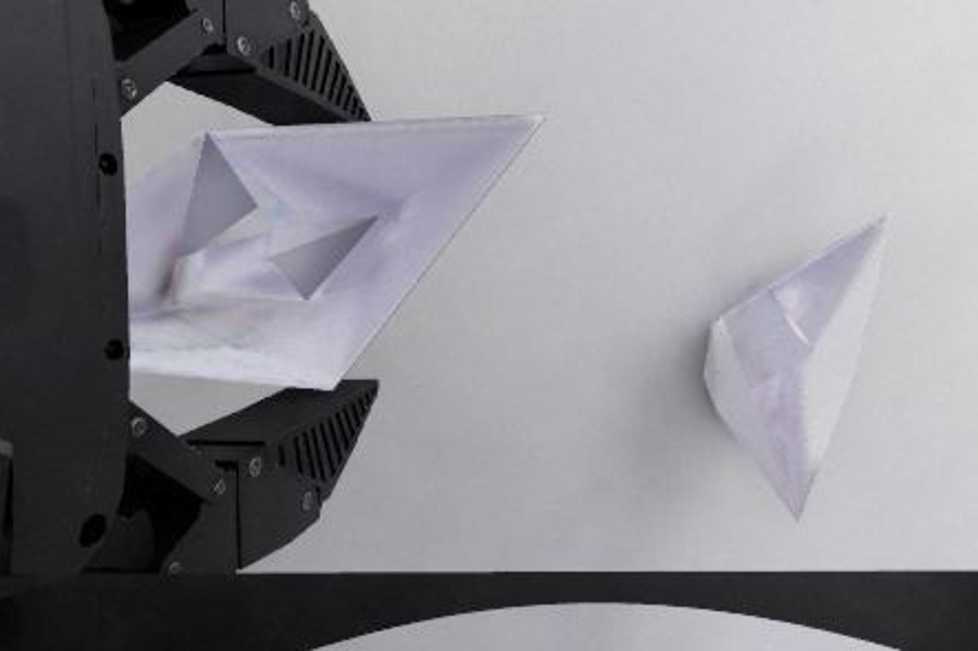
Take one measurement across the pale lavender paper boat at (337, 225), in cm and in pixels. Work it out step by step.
Real size ≈ 8.0 cm
Opposite edges: (333, 123), (345, 374)
Size in the image = √((345 - 333)² + (374 - 123)²) = 251 px
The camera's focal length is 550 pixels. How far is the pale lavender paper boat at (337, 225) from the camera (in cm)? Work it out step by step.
Depth = focal length · real size / size in the image = 550 · 8.0 / 251 = 17.5 cm
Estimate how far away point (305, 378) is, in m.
0.177
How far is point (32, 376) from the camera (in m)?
0.062
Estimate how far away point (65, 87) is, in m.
0.067
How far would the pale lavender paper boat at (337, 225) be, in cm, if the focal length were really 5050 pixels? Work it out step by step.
Depth = focal length · real size / size in the image = 5050 · 8.0 / 251 = 161.0 cm
